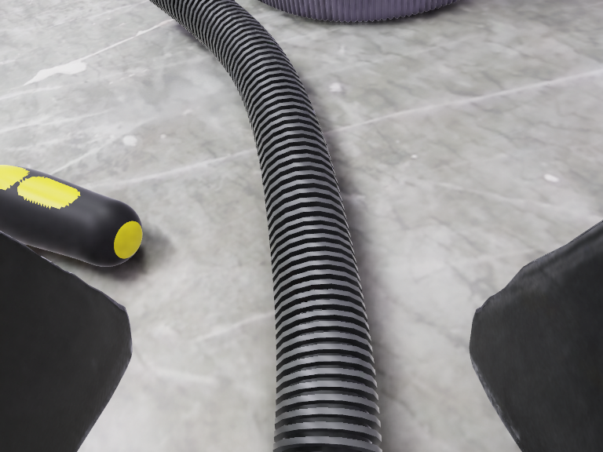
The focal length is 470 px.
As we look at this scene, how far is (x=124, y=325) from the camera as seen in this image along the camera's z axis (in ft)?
0.30

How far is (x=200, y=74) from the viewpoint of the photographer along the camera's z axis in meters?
0.23

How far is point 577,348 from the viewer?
6.1cm

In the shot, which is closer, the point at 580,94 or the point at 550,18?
the point at 580,94

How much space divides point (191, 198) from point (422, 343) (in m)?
0.10

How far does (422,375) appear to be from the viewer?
13.0cm

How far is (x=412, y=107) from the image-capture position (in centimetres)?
19.6

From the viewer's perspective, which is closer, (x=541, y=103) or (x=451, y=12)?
(x=541, y=103)

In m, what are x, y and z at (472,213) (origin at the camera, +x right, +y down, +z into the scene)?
(0.059, -0.004, 0.161)

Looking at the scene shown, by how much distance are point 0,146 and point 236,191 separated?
0.13m

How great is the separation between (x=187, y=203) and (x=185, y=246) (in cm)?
2.0

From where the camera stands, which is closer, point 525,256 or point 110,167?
point 525,256

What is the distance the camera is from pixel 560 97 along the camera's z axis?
18.8 cm

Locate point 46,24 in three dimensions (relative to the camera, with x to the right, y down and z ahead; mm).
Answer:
(-157, -124, 288)

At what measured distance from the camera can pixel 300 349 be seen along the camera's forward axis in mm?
113

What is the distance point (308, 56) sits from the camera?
22.9cm

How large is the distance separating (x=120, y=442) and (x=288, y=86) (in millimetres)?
131

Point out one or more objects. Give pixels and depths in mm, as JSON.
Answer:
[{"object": "dark grey ribbed tube", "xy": [298, 195], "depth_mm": 143}]
